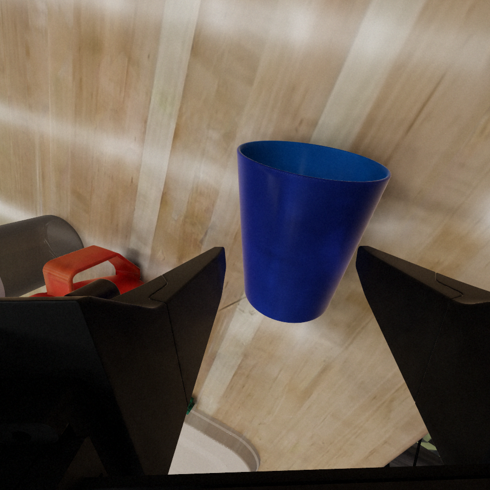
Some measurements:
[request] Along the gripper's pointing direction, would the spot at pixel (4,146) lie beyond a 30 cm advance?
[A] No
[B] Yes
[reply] A
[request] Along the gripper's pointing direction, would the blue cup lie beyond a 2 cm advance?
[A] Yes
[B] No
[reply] B
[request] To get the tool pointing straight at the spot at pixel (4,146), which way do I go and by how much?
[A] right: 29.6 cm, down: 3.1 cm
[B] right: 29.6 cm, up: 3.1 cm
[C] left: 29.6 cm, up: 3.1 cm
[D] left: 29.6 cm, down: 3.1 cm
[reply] C
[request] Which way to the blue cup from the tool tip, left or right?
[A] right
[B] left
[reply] A
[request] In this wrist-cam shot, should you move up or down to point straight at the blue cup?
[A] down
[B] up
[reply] B
